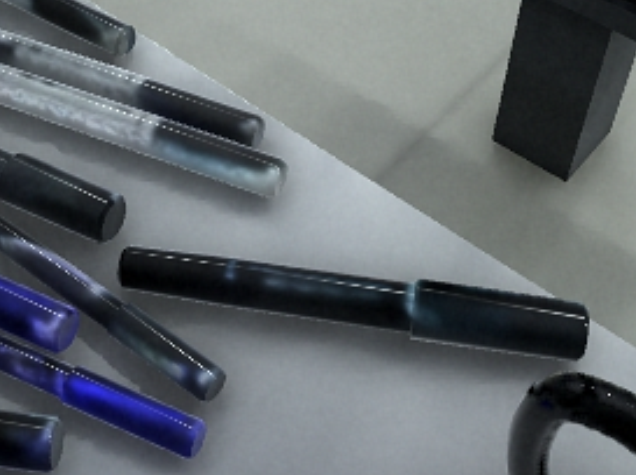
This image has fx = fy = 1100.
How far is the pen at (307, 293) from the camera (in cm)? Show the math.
Actual size: about 13.8 cm
Edges: (118, 266), (588, 333)
Apparent size = sqrt((588 - 118)^2 + (333 - 266)^2) = 475 px
Distance from the camera = focal length * actual size / apparent size = 1100 * 13.8 / 475 = 32.0 cm
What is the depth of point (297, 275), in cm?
32.7
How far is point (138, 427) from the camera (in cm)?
30.5
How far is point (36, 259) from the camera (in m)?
0.343
